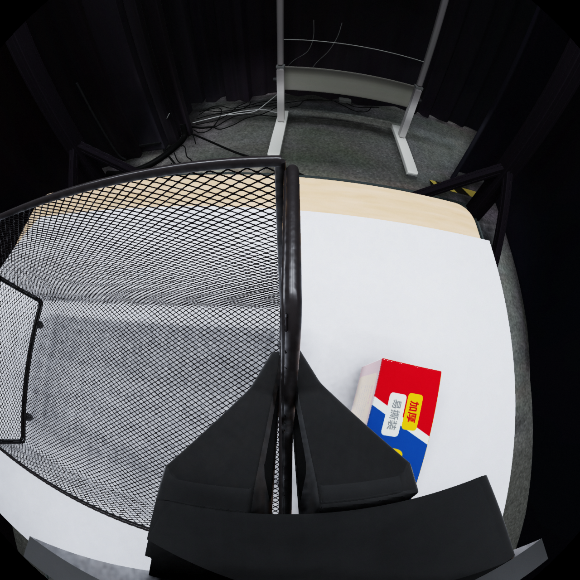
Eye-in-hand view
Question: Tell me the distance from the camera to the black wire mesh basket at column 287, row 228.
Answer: 6.0 cm

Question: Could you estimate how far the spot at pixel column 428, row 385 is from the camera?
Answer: 15.7 cm

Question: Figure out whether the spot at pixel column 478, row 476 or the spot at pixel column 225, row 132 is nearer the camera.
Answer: the spot at pixel column 478, row 476

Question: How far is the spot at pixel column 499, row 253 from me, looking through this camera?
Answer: 90.1 cm

